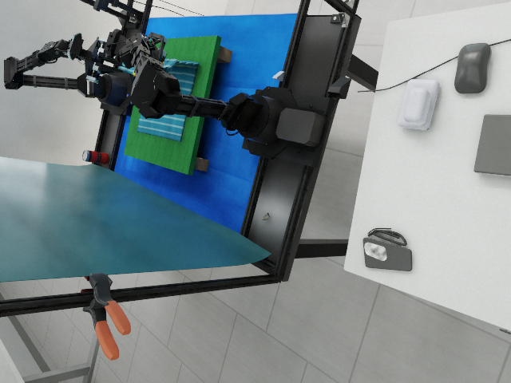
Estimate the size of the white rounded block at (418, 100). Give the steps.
Real size ≈ 11.1 cm
Edge pixels: (412, 128), (424, 79)
Apparent size = √((424 - 412)² + (128 - 79)²) = 50 px
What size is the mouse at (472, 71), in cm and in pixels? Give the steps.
Real size ≈ 10.5 cm
Edge pixels: (469, 94), (476, 43)
Apparent size = √((476 - 469)² + (94 - 43)²) = 51 px
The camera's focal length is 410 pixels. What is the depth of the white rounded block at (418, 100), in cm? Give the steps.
Distance from the camera = focal length × real size / apparent size = 410 × 11.1 / 50 = 91.0 cm
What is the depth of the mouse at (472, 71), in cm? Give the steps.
Distance from the camera = focal length × real size / apparent size = 410 × 10.5 / 51 = 84.4 cm
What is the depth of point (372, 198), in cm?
101.8
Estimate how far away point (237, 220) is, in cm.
130.4
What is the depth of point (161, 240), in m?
1.119
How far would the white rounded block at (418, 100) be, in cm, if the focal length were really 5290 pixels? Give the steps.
Distance from the camera = focal length × real size / apparent size = 5290 × 11.1 / 50 = 1174.4 cm
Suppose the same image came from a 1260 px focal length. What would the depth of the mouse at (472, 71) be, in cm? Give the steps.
Distance from the camera = focal length × real size / apparent size = 1260 × 10.5 / 51 = 259.4 cm
